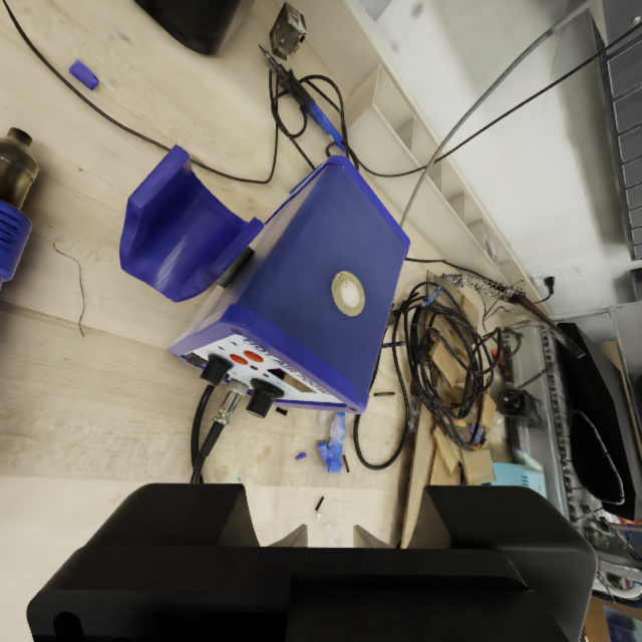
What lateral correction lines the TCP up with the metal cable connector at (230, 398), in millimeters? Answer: 77mm to the left
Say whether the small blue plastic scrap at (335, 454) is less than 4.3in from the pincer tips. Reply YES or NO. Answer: NO
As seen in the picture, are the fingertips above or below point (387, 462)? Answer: below
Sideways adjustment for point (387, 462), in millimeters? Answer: 81mm to the right
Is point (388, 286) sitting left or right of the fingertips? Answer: right
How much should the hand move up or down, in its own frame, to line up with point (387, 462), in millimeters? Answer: 126mm down
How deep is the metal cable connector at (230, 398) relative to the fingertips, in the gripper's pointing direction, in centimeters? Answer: 7.8cm
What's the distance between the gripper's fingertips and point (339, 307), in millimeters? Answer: 115mm
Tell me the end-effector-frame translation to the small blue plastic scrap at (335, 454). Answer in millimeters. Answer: 8mm to the right, 74mm down and 148mm forward
